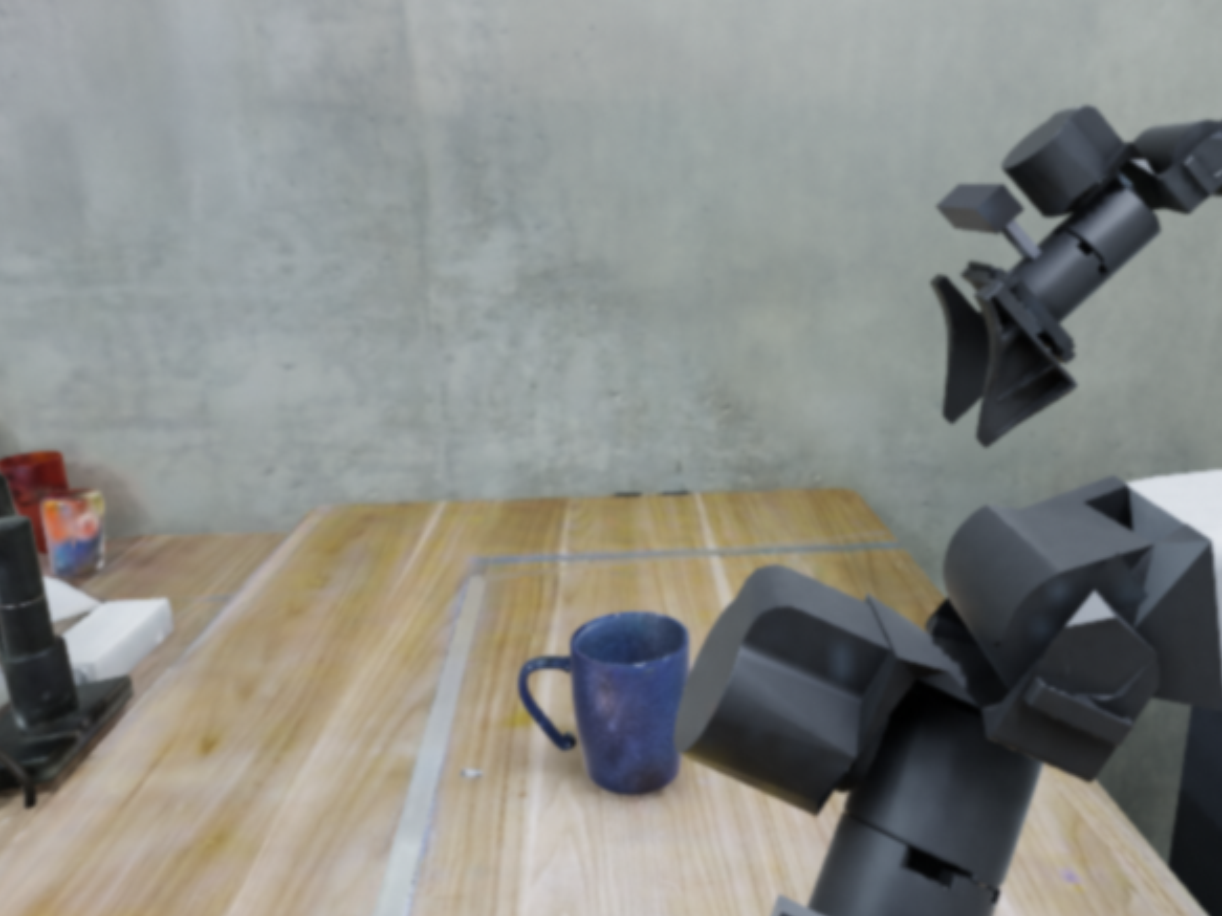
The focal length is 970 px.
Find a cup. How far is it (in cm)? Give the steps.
Location: (646, 667)
Opposite edges: (603, 616), (603, 789)
Size in pixels = 789 − 616 = 173 px
Real size ≈ 11.9 cm
Depth = focal length × real size ÷ size in pixels = 970 × 11.9 ÷ 173 = 66.7 cm
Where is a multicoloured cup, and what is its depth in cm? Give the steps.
Location: (74, 556)
Opposite edges: (72, 488), (72, 575)
Size in pixels = 575 − 488 = 87 px
Real size ≈ 10.8 cm
Depth = focal length × real size ÷ size in pixels = 970 × 10.8 ÷ 87 = 120.4 cm
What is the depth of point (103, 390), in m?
1.285
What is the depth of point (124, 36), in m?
1.175
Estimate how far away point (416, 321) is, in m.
1.269
